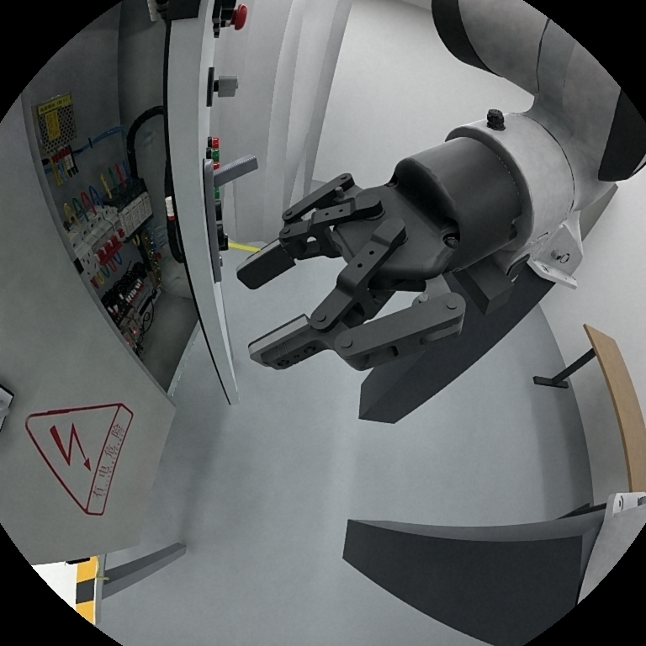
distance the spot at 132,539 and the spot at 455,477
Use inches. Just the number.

62.4

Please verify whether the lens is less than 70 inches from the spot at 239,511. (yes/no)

Yes.

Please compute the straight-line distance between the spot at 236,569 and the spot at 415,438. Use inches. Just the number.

47.4

